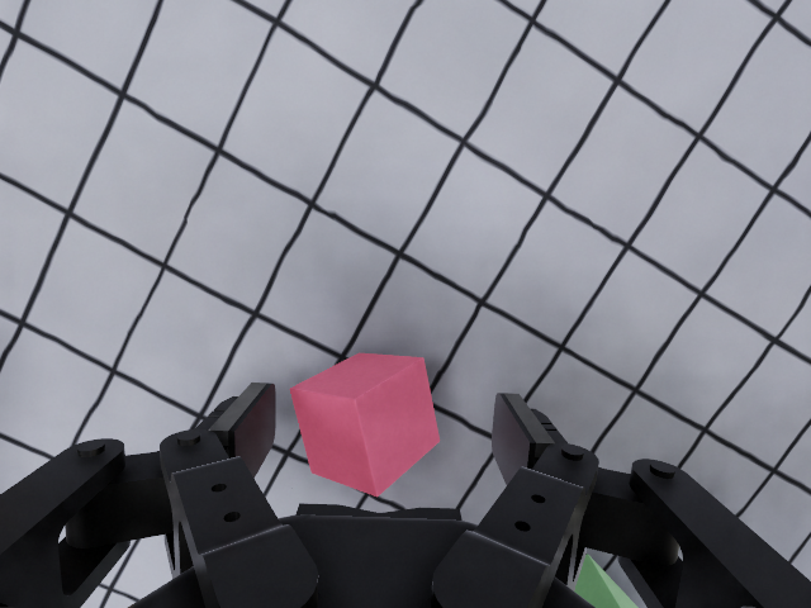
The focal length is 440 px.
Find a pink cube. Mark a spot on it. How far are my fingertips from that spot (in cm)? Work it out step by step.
Where the fingertips would meet: pixel (385, 412), depth ≈ 15.2 cm
Pink cube: pixel (349, 424), depth ≈ 13.8 cm
Forward = object depth - fingertip depth = 13.8 - 15.2 = -1.4 cm
Right of the fingertips ≈ -1.1 cm
Down from the fingertips ≈ 0.0 cm
Straight-line distance = √(forward² + right² + down²) = √((-1.4)² + (-1.1)² + 0.0²) = 1.8 cm
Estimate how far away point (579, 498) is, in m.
0.081
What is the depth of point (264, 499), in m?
0.075
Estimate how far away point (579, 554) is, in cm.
10.1
